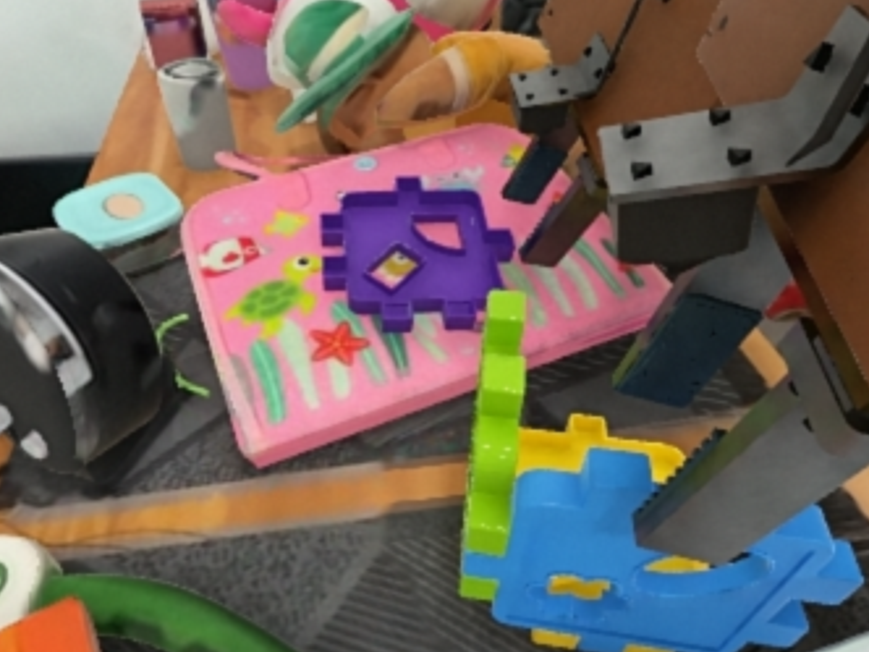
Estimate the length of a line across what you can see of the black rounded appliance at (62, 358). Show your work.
True size ≈ 13.2 cm
Edges: (16, 233), (106, 478)
Apparent size = sqrt((106 - 16)^2 + (478 - 233)^2) = 261 px
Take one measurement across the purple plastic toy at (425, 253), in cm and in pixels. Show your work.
True size ≈ 11.6 cm
Edges: (329, 253), (512, 253)
Apparent size = 512 - 329 = 183 px
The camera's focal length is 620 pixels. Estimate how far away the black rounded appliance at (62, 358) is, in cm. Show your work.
Depth = focal length * true size / apparent size = 620 * 13.2 / 261 = 31.4 cm
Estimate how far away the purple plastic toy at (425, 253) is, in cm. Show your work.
Depth = focal length * true size / apparent size = 620 * 11.6 / 183 = 39.3 cm
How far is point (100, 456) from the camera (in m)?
0.326
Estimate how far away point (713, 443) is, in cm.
13.8
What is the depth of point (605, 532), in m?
0.202
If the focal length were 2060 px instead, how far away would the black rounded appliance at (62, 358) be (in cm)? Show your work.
Depth = focal length * true size / apparent size = 2060 * 13.2 / 261 = 104.2 cm
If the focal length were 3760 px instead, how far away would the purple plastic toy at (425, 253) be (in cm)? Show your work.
Depth = focal length * true size / apparent size = 3760 * 11.6 / 183 = 238.3 cm
